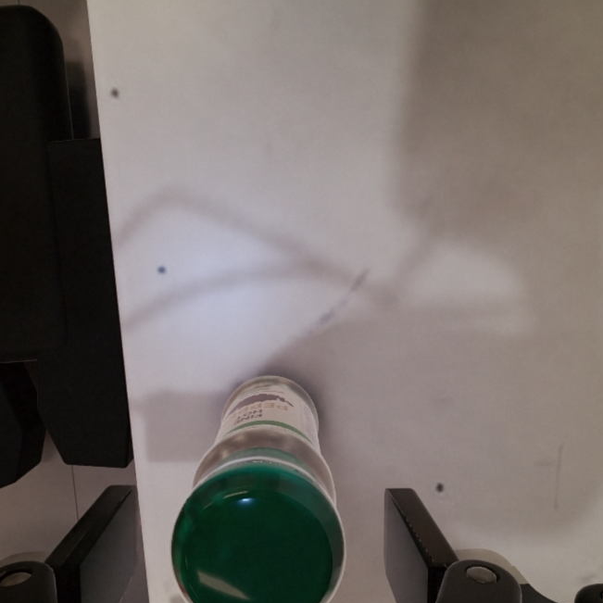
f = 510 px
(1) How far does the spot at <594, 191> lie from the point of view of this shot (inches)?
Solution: about 8.2 inches
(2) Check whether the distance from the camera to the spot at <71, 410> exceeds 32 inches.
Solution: no
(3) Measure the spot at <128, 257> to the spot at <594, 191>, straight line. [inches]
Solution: about 7.4 inches
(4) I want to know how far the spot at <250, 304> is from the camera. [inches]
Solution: about 8.1 inches
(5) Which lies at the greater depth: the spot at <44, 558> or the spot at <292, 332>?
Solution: the spot at <292, 332>
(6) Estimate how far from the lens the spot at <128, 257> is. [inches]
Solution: about 8.0 inches
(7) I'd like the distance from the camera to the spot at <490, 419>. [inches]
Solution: about 8.3 inches
